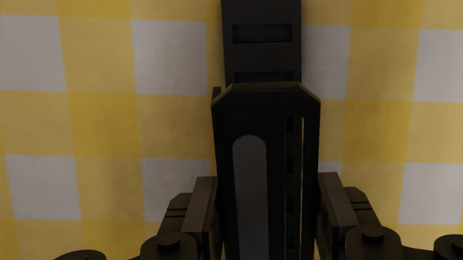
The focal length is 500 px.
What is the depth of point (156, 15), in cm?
18.7
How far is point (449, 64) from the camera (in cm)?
19.8
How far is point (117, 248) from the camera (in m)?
0.217
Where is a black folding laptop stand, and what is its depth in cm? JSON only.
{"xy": [267, 69], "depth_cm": 18.7}
